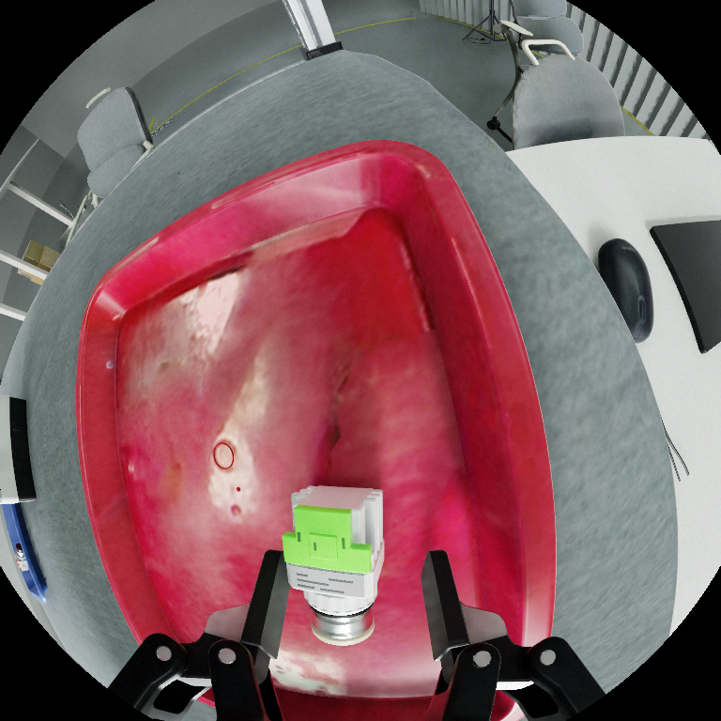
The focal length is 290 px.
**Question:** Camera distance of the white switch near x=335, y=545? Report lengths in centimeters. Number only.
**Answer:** 7.3

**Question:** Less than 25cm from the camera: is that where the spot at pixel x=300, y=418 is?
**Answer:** yes

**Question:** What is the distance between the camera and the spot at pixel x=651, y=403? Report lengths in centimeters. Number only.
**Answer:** 8.6

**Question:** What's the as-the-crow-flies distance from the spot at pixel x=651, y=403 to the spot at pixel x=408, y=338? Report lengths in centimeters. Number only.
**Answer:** 12.7

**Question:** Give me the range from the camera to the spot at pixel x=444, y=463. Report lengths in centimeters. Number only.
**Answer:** 10.1

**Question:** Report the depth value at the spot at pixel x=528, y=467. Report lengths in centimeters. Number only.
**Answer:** 7.2

